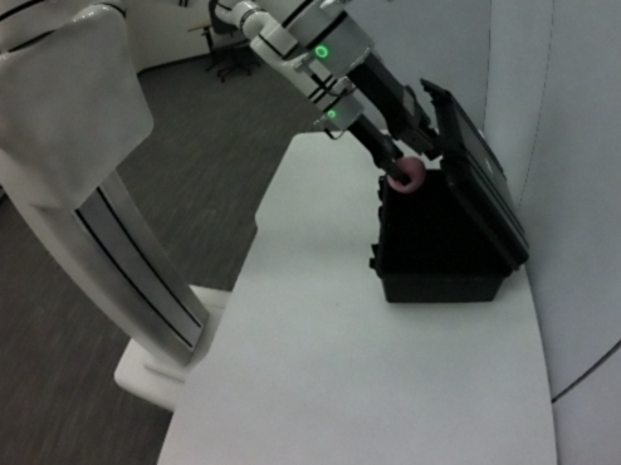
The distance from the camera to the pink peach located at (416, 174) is 56.1 cm.
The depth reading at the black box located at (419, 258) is 61.6 cm.
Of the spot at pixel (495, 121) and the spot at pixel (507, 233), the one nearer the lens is the spot at pixel (507, 233).
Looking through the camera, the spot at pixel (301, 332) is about 57.7 cm away.
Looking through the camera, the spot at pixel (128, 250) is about 75.4 cm away.
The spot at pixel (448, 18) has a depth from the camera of 70.1 cm.
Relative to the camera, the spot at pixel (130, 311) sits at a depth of 76.2 cm.
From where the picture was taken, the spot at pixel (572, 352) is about 34.7 cm away.
